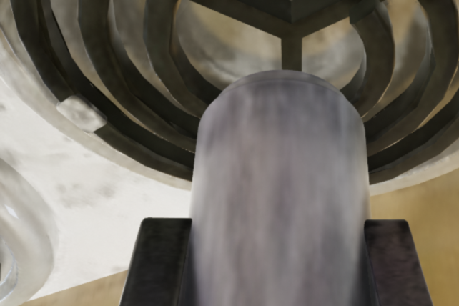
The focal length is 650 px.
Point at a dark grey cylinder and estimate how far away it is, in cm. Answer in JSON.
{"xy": [287, 242], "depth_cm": 8.1}
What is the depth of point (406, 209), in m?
0.185
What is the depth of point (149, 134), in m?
0.151
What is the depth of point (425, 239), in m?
0.177
